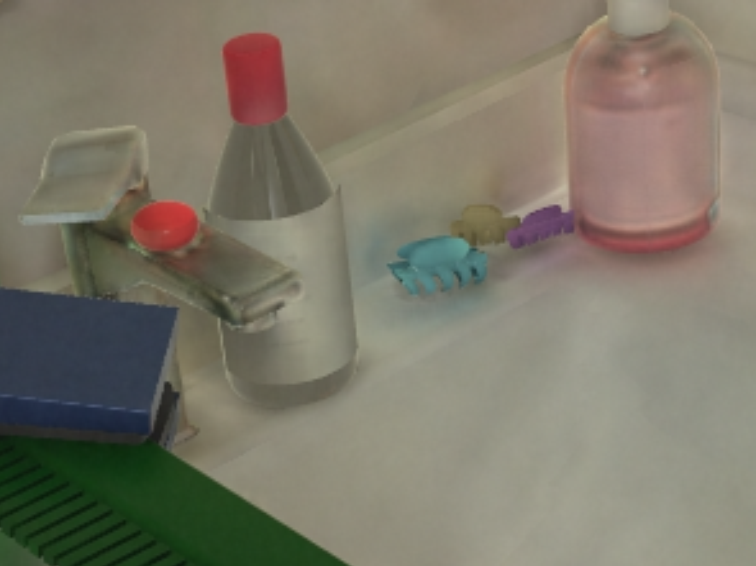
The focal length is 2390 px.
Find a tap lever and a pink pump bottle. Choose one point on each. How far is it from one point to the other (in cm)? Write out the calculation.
Tap lever: pixel (67, 188), depth: about 100.5 cm
Pink pump bottle: pixel (659, 134), depth: about 117.6 cm
Difference across the image: about 28.8 cm
Depth difference = 117.6 - 100.5 = 17.1 cm
Total distance = sqrt(difference across the image^2 + depth difference^2) = sqrt(28.8^2 + 17.1^2) = 33.5 cm
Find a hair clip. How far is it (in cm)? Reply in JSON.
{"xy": [470, 265], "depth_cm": 120.1}
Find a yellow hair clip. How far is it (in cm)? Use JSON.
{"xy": [488, 226], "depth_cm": 123.9}
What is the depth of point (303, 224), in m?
1.082
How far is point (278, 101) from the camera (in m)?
1.071
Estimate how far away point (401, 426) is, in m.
1.162
